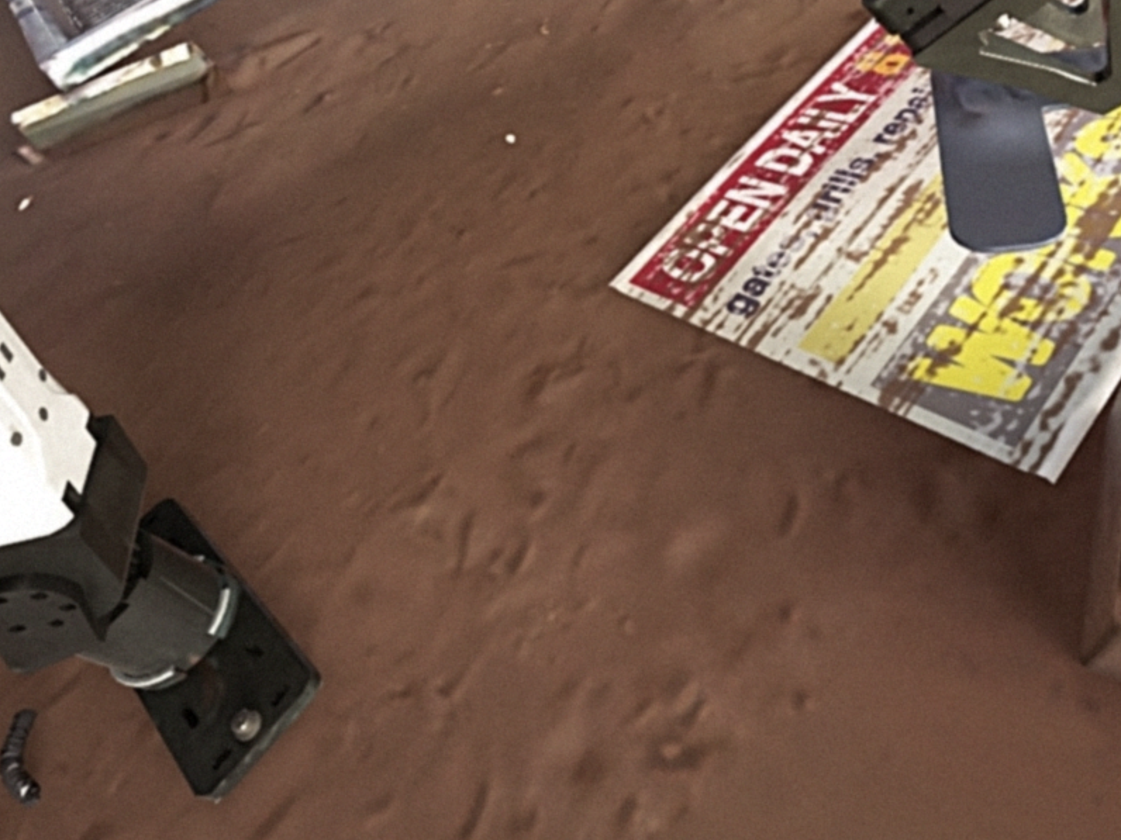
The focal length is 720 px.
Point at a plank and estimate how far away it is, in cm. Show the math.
Position in the image: (152, 102)
Endpoints: (29, 139), (216, 64)
Span in the image = sqrt((216 - 29)^2 + (139 - 64)^2) = 201 px
True span: about 26.2 cm
Depth = focal length * true span / span in the image = 720 * 26.2 / 201 = 93.9 cm
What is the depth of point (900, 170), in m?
0.49
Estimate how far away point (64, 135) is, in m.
0.93
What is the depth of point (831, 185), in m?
0.50
